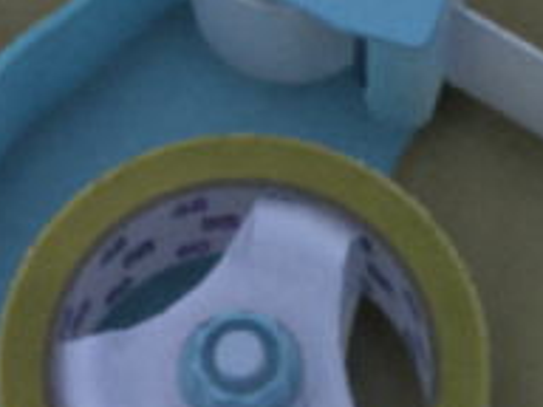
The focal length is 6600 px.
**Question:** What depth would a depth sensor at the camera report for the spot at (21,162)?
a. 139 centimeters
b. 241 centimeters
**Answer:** a

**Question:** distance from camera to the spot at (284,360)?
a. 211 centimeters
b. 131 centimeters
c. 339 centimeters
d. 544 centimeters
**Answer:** b

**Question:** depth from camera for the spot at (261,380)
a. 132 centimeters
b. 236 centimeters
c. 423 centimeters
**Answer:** a

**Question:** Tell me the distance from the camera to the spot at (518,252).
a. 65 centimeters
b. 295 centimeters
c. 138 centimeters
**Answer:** c

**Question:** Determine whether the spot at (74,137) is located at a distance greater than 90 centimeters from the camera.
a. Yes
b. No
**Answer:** a

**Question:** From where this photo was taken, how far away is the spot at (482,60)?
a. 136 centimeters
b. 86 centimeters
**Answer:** a

